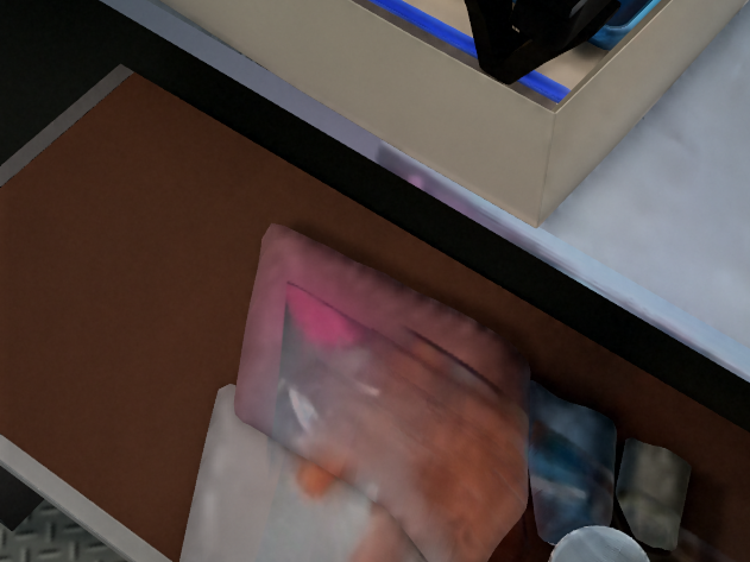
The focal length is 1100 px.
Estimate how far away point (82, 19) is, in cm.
119.7
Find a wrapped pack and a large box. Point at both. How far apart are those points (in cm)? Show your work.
Wrapped pack: at (638, 494), depth ≈ 86.6 cm
Large box: at (461, 108), depth ≈ 38.5 cm
Gap across the image ≈ 26.1 cm
Depth gap = 86.6 - 38.5 = 48.1 cm
Straight-line distance = √(gap across the image² + depth gap²) = √(26.1² + 48.1²) = 54.7 cm
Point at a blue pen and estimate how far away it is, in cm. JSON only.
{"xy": [430, 27], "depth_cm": 45.1}
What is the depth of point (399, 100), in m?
0.403
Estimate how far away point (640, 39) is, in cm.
38.4
